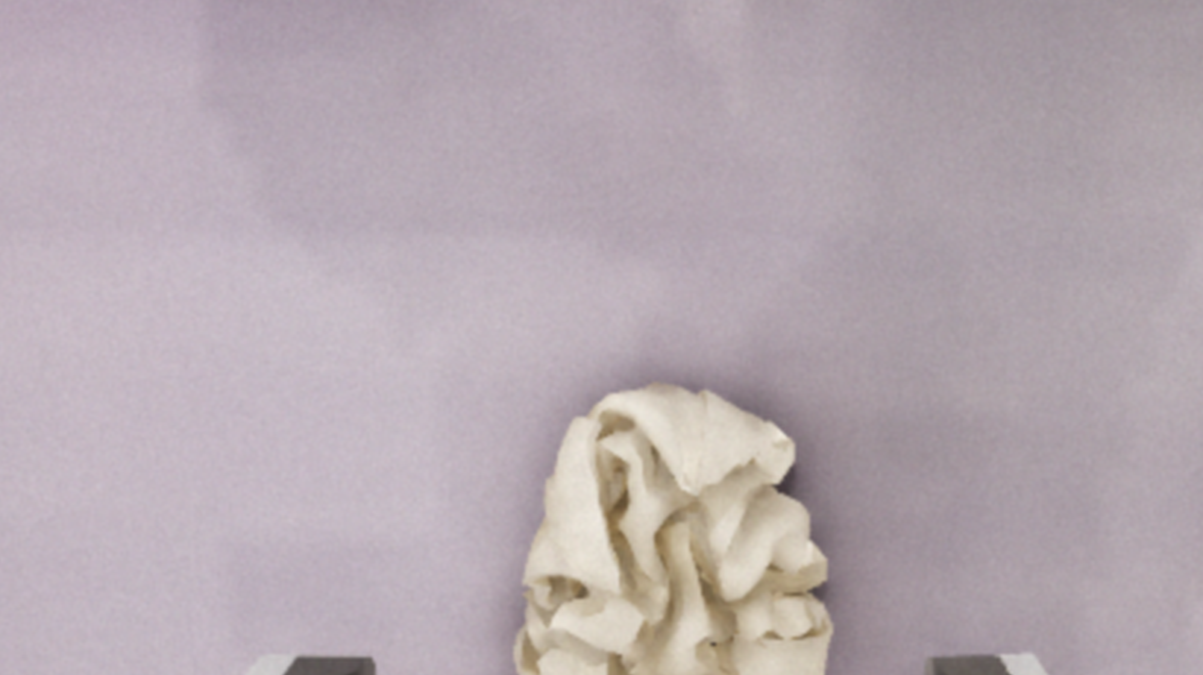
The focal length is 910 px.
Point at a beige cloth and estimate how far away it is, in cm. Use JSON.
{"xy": [602, 567], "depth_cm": 17.9}
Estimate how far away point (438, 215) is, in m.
0.194
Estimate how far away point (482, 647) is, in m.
0.216
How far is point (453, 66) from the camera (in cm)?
18.7
